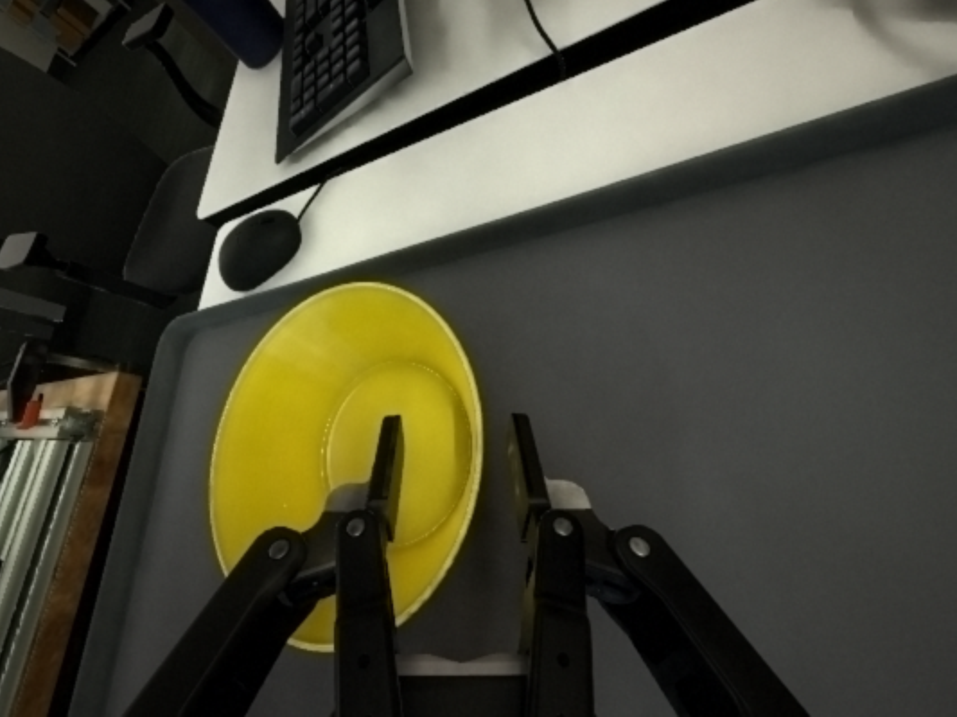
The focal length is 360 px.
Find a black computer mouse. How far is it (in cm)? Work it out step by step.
Position in the image: (275, 239)
Edges: (221, 278), (294, 217)
Size in the image = √((294 − 221)² + (278 − 217)²) = 95 px
Actual size ≈ 9.3 cm
Distance = focal length × actual size ÷ size in the image = 360 × 9.3 ÷ 95 = 35.2 cm
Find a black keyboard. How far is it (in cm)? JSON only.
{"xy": [372, 58], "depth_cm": 32.0}
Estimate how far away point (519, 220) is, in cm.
22.2
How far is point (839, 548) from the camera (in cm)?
13.9
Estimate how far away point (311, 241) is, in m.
0.349
